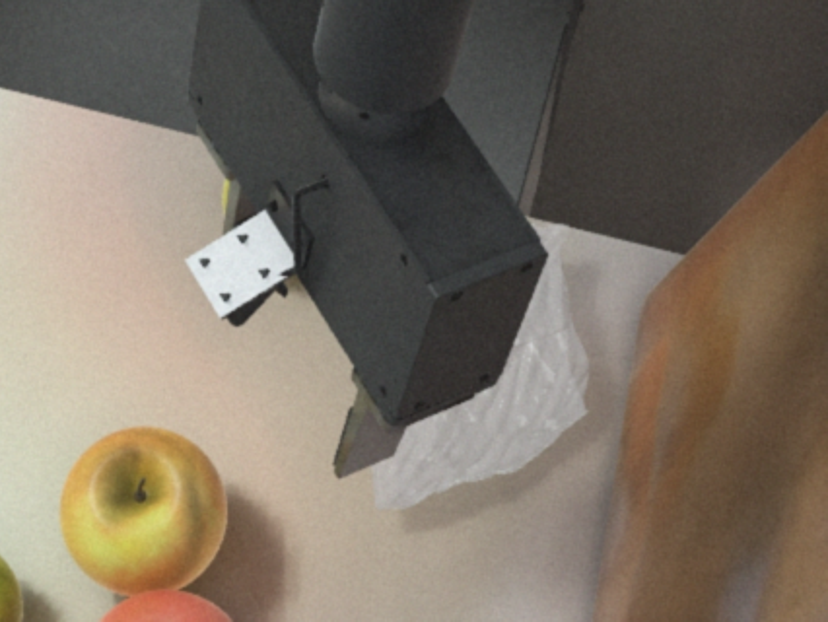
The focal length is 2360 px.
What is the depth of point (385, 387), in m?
0.806
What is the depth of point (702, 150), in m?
2.048
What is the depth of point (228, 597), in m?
1.088
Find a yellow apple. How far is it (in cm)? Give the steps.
Pixel: (133, 514)
Edges: (60, 511), (227, 511)
Size in pixels = 227 - 60 = 167 px
True size ~ 7.4 cm
Depth = focal length * true size / size in pixels = 2360 * 7.4 / 167 = 104.6 cm
